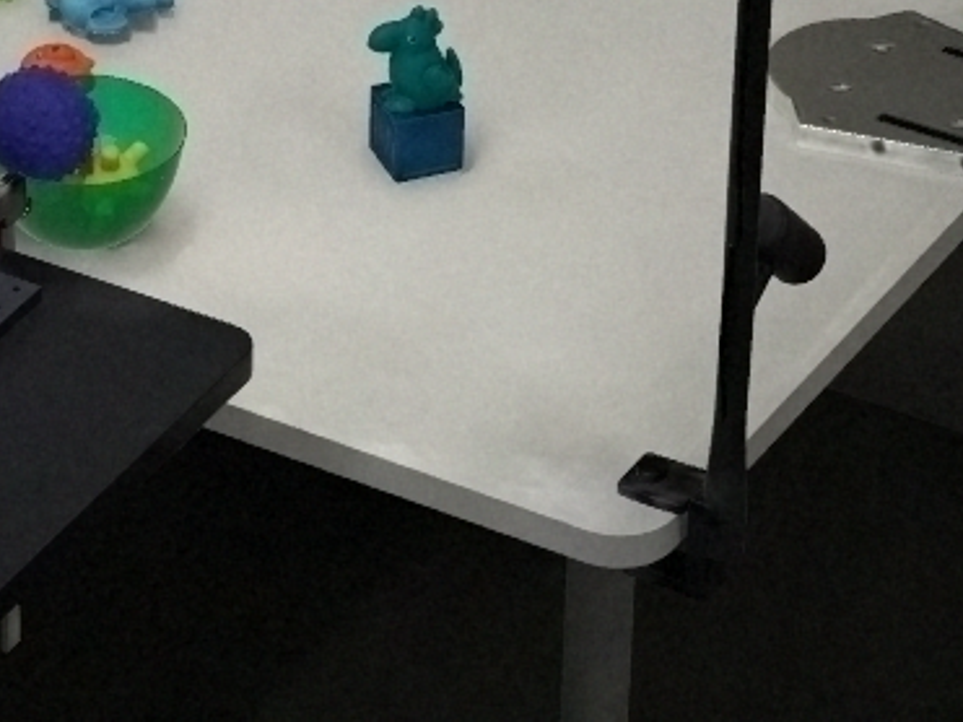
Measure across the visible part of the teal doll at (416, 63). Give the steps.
Physical span ≈ 7.0 cm
Opposite edges: (402, 18), (430, 108)
Span in the image = √((430 − 402)² + (108 − 18)²) = 94 px
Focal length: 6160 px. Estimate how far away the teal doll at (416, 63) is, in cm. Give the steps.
Depth = focal length × physical span ÷ span in the image = 6160 × 7.0 ÷ 94 = 458.7 cm
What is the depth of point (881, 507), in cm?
542.6
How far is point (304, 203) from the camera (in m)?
4.477
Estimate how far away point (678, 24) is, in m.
4.693
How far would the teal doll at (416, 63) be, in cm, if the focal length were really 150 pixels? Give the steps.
Depth = focal length × physical span ÷ span in the image = 150 × 7.0 ÷ 94 = 11.2 cm
